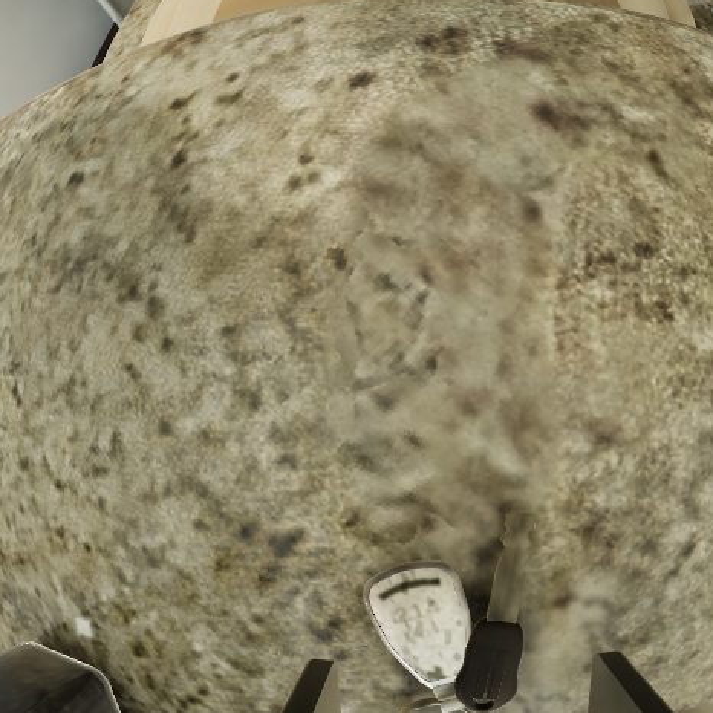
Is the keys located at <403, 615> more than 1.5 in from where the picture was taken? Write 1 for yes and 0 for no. 1
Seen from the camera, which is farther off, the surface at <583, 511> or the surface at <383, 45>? surface at <383, 45>
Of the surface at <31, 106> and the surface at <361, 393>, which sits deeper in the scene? surface at <31, 106>
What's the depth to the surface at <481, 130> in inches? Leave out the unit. 4.3
